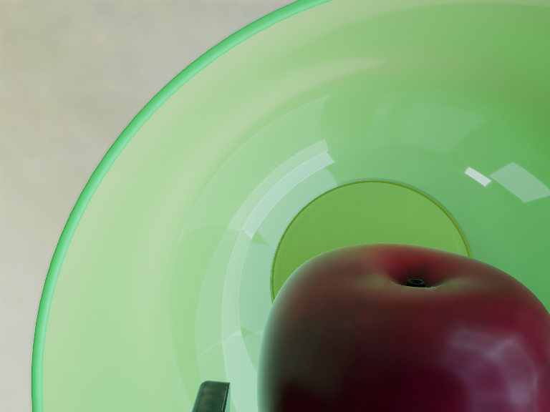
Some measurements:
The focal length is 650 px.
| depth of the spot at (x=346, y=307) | 0.141 m |
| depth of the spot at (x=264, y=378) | 0.153 m |
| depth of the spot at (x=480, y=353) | 0.131 m |
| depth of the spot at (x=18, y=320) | 0.207 m |
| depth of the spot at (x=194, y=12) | 0.193 m |
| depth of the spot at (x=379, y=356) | 0.132 m |
